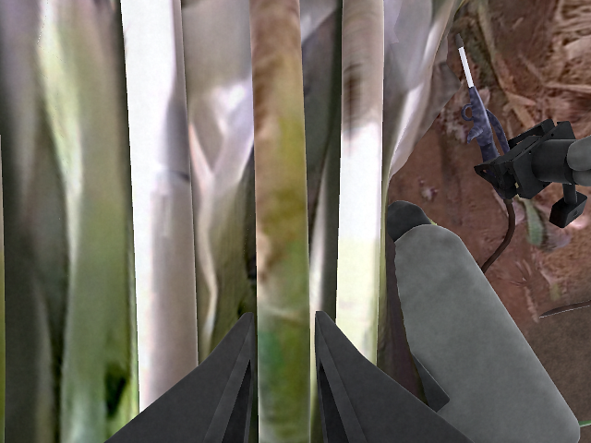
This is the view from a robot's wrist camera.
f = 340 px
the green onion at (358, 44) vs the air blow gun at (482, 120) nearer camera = the green onion
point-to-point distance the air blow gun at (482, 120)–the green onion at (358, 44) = 464 mm
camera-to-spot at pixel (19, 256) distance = 116 mm
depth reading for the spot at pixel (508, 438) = 481 mm
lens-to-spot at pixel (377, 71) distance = 155 mm
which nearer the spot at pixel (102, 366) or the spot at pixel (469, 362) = the spot at pixel (102, 366)
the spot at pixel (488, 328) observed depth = 421 mm
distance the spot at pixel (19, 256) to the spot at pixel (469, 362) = 473 mm
